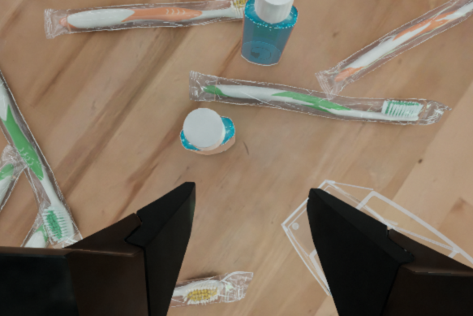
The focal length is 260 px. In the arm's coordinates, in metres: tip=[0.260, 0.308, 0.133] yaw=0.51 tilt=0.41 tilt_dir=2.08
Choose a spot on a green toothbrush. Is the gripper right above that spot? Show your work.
Green toothbrush: at (27, 146)
Where the gripper would land: (242, 180)
Offset right in the picture: about -0.182 m
Offset up in the picture: about 0.021 m
Picture right, in the arm's axes = (cos(yaw), sin(yaw)) = (cos(0.51), sin(0.51)) = (0.873, 0.488)
Picture up, in the arm's axes = (-sin(yaw), cos(yaw)) = (-0.488, 0.873)
Move = offset right * picture right + offset up * picture up = -0.182 * (0.873, 0.488) + 0.021 * (-0.488, 0.873) = (-0.169, -0.070) m
Goal = tip + move = (0.260, 0.308) + (-0.169, -0.070) = (0.091, 0.238) m
Length of the move = sqrt((-0.169)^2 + (-0.070)^2) = 0.183 m
Lined up (within 0.02 m)? 0.183 >= 0.02, so no
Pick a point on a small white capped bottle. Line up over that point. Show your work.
Small white capped bottle: at (264, 44)
Where the gripper would land: (242, 180)
Offset right in the picture: about 0.010 m
Offset up in the picture: about 0.103 m
Picture right, in the arm's axes = (cos(yaw), sin(yaw)) = (cos(0.51), sin(0.51)) = (0.873, 0.488)
Picture up, in the arm's axes = (-sin(yaw), cos(yaw)) = (-0.488, 0.873)
Move = offset right * picture right + offset up * picture up = 0.010 * (0.873, 0.488) + 0.103 * (-0.488, 0.873) = (-0.042, 0.095) m
Goal = tip + move = (0.260, 0.308) + (-0.042, 0.095) = (0.218, 0.403) m
Length of the move = sqrt((-0.042)^2 + 0.095^2) = 0.104 m
Lined up already (within 0.02 m)? 0.104 >= 0.02, so no
